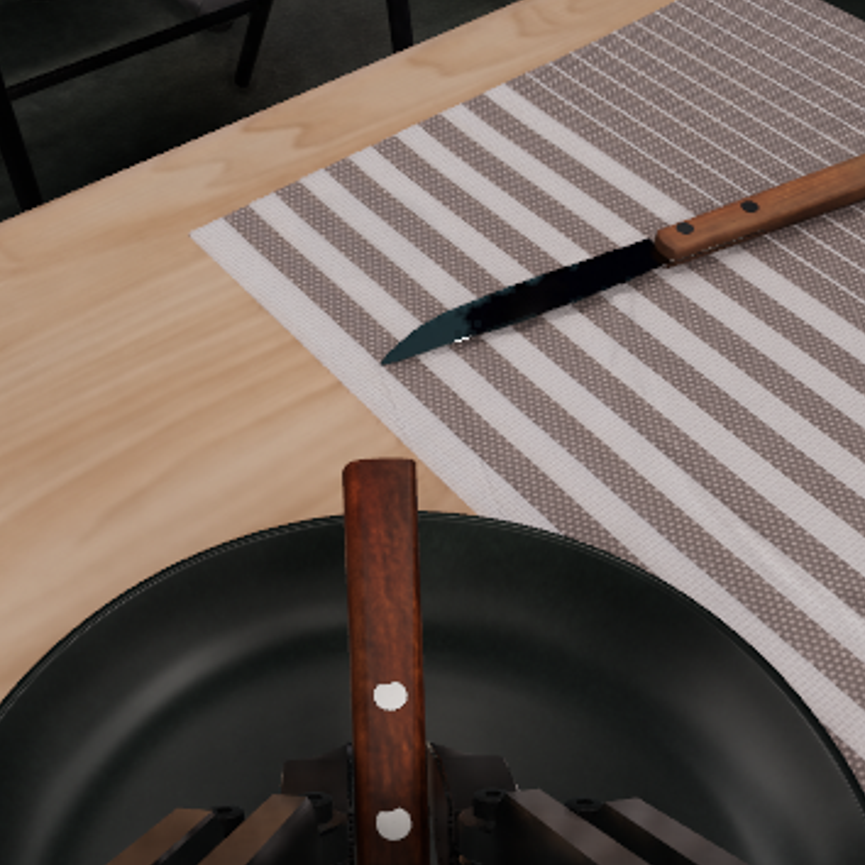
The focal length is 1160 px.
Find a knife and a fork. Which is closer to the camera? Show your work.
Knife: at (712, 230), depth: about 39.7 cm
Fork: at (392, 494), depth: about 25.7 cm
Comparison: 25.7 < 39.7
Closer to the camera: fork
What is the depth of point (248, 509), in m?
0.340
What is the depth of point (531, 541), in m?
0.295
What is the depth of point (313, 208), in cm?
42.0
